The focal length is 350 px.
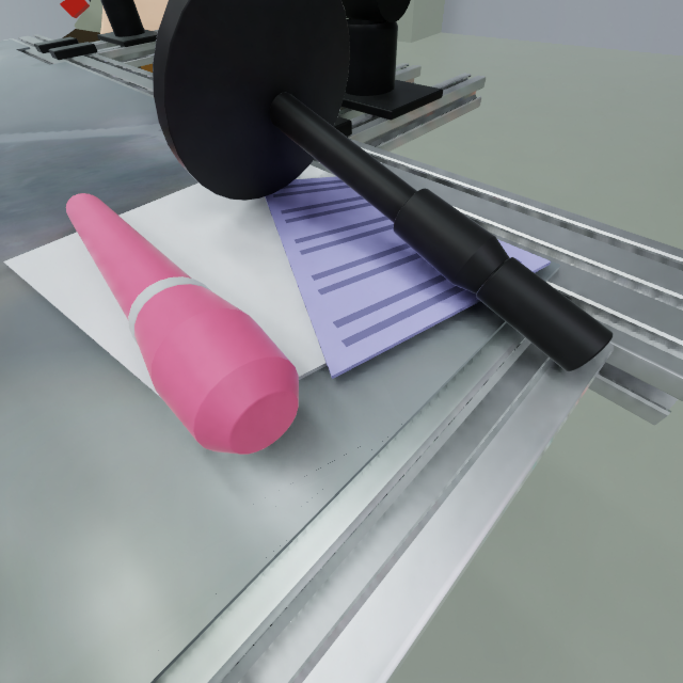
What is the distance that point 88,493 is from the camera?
0.364 ft

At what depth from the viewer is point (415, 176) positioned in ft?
0.808

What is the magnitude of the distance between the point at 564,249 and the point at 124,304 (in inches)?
8.19

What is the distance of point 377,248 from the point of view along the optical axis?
0.588 ft

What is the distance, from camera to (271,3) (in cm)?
14.2

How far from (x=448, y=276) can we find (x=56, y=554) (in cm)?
15.8

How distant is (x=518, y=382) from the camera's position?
148mm

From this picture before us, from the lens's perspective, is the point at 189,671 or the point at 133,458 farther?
the point at 133,458

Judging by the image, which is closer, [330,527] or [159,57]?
[330,527]

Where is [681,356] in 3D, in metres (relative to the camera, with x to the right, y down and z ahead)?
(0.142, 0.006, 0.146)

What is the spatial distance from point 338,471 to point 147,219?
19.5cm

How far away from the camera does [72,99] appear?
0.404m

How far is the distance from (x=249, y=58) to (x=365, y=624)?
20.7 cm

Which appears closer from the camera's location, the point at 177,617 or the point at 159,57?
the point at 177,617

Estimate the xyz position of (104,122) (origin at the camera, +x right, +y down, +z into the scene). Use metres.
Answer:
(-0.235, -0.217, 0.346)

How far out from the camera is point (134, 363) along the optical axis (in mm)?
141

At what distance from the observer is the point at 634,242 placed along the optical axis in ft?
0.609
